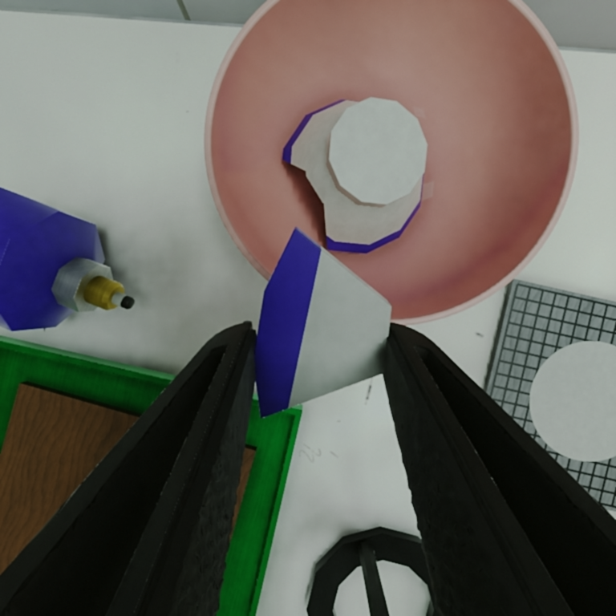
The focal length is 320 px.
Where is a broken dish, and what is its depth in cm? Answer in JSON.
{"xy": [376, 159], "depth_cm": 14.0}
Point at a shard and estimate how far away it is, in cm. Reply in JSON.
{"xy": [301, 310], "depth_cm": 6.8}
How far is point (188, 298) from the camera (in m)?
0.203
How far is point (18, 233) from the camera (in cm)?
14.1
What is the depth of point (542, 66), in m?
0.131
